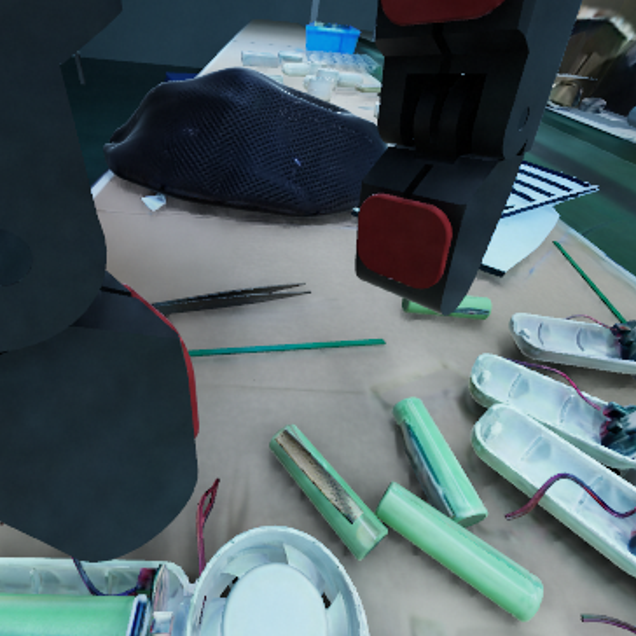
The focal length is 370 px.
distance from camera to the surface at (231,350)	183 millimeters
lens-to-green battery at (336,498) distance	123 millimeters
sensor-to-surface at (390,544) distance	131 millimeters
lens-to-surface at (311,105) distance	317 millimeters
